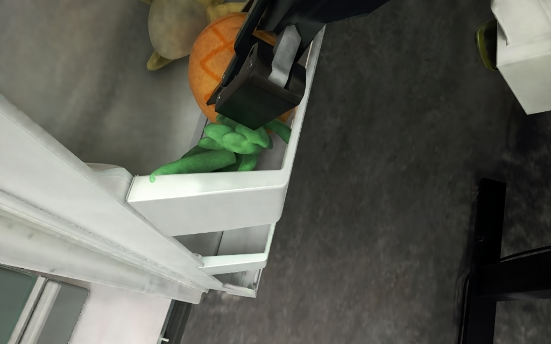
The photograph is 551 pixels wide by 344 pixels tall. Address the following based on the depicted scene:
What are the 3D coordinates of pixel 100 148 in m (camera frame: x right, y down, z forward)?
(-0.140, -0.019, 0.324)

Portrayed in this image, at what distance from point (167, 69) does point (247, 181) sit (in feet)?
0.570

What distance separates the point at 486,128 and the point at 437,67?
269mm

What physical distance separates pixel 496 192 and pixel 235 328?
835 millimetres

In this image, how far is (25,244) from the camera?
28.2 centimetres

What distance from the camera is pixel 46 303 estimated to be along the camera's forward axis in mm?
712

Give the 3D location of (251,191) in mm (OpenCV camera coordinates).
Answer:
(-14, 11, 228)

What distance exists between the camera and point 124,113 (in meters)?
0.335

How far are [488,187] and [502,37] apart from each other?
1.148 meters

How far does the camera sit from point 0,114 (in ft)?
0.406

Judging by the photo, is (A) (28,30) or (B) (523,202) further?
(B) (523,202)

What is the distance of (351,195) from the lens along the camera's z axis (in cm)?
123.1

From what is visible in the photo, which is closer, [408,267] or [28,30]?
[28,30]

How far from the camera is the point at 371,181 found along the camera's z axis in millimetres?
1249

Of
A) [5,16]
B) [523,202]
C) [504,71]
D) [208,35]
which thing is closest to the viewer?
[504,71]

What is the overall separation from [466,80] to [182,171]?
1386mm

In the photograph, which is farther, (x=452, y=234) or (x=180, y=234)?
(x=452, y=234)

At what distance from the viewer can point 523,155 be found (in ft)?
4.251

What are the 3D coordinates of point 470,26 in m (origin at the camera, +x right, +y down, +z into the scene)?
(0.708, -0.530, 1.464)

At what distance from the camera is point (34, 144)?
14.4 cm

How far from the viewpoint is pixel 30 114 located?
0.858 ft

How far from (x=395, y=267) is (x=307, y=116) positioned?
0.543 m

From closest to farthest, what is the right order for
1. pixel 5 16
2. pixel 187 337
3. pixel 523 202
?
pixel 5 16
pixel 187 337
pixel 523 202
